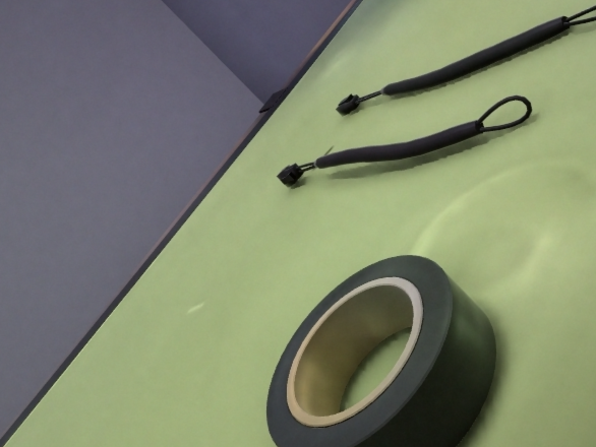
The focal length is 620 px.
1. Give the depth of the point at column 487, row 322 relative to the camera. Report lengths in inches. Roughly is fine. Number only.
6
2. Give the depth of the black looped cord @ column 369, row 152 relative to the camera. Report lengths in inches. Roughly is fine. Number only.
10
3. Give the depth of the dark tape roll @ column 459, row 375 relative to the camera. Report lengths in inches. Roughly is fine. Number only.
5
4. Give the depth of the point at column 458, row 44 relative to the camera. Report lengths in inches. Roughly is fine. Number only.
11
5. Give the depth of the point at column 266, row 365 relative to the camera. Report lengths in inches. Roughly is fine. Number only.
8
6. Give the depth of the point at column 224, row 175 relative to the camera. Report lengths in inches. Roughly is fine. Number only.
18
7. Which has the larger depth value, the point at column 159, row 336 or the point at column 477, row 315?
point at column 159, row 336
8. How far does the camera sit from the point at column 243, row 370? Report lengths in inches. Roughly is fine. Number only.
9
